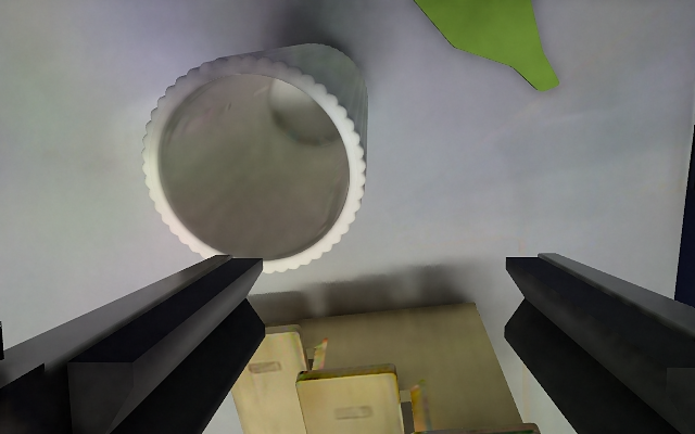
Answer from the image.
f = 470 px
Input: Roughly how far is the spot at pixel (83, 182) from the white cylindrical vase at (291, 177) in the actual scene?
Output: About 210 millimetres.
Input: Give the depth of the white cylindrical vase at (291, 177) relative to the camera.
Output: The depth is 271 millimetres.
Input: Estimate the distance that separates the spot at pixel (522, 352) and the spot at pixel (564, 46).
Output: Just about 296 millimetres.
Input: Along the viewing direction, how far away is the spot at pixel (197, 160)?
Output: I'd estimate 196 millimetres.
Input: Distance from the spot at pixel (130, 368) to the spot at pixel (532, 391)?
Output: That's roughly 451 millimetres.
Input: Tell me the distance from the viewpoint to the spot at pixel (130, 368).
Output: Depth: 52 millimetres.
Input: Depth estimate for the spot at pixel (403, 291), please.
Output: The depth is 402 millimetres.
